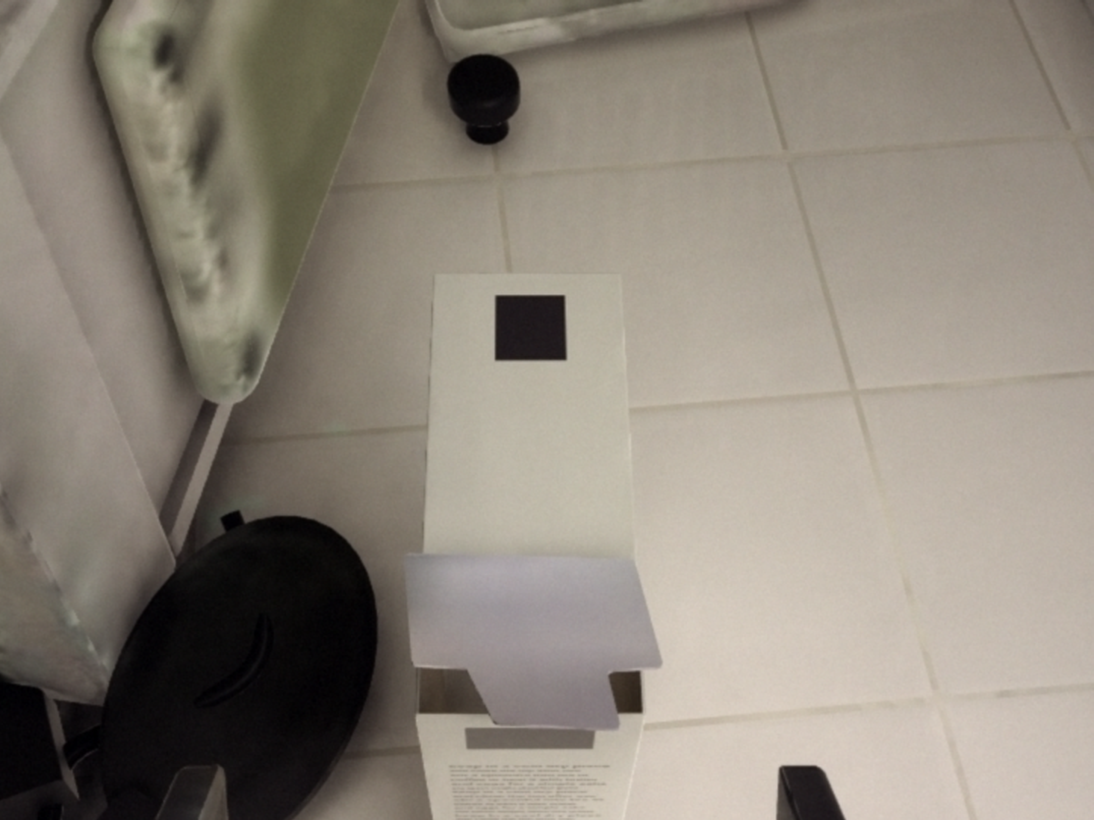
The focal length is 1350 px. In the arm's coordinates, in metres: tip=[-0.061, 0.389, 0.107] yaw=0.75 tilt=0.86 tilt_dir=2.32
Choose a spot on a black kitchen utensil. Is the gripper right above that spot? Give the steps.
Black kitchen utensil: pixel (156, 736)
Spot straight below the gripper: below the image
Offset right in the image ≈ -0.099 m
Offset up in the image ≈ 0.070 m
Image right, in the arm's axes = (cos(yaw), sin(yaw)) = (cos(0.75), sin(0.75)) = (0.732, 0.682)
Image up, in the arm's axes = (-sin(yaw), cos(yaw)) = (-0.682, 0.732)
Move = offset right * image right + offset up * image up = -0.099 * (0.732, 0.682) + 0.070 * (-0.682, 0.732) = (-0.120, -0.016) m
Target = tip + move = (-0.061, 0.389) + (-0.120, -0.016) = (-0.181, 0.373) m
Distance to move = sqrt((-0.120)^2 + (-0.016)^2) = 0.121 m
Lined up (within 0.02 m)? 0.121 >= 0.02, so no
